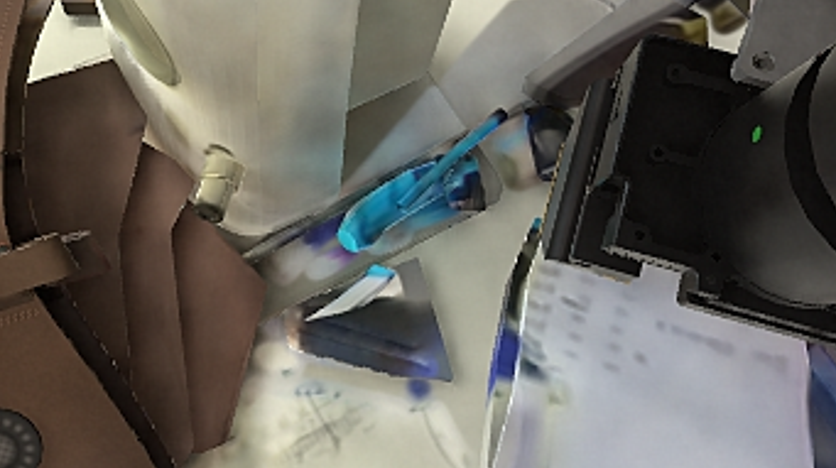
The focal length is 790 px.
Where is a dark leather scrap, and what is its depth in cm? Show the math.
Position in the image: (400, 344)
Edges: (313, 355), (436, 318)
Span in pixels = sqrt((436 - 313)**2 + (355 - 318)**2) = 128 px
Actual span ~ 6.3 cm
Depth = focal length * actual span / span in pixels = 790 * 6.3 / 128 = 38.9 cm
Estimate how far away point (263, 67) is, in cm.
27.5
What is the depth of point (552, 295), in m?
0.288
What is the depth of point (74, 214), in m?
0.350
